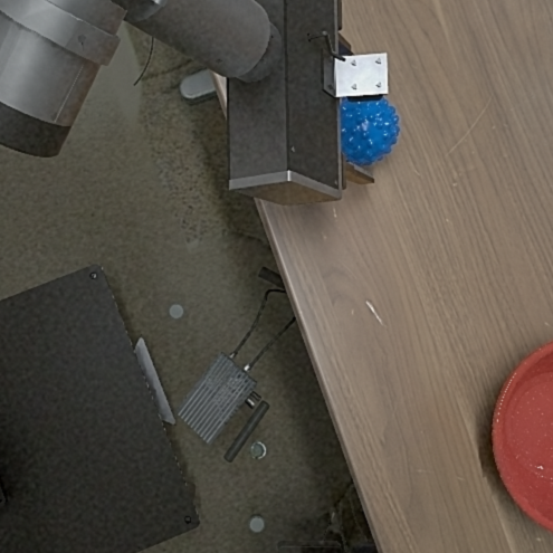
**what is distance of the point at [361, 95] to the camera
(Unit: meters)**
It's about 0.4 metres away.

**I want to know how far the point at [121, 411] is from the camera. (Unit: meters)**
It's about 1.0 metres away.

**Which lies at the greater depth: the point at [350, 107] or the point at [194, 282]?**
The more distant is the point at [194, 282].

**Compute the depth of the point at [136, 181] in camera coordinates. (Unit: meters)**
Roughly 1.4 metres.

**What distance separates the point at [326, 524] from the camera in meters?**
Estimated at 1.4 metres.

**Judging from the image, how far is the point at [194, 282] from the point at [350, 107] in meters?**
Estimated: 0.9 metres.

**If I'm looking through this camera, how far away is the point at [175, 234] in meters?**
I'd say 1.4 metres.

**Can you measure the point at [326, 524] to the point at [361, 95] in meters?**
~1.2 metres

